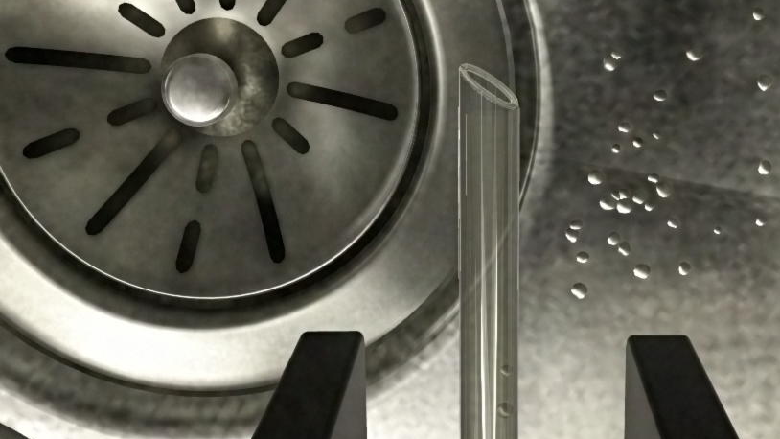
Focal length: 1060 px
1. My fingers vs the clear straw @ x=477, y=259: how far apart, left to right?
Roughly 3 mm left.
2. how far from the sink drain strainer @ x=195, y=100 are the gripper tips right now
94 mm.
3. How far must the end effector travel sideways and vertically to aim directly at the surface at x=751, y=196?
The move is 45 mm right and 13 mm up.
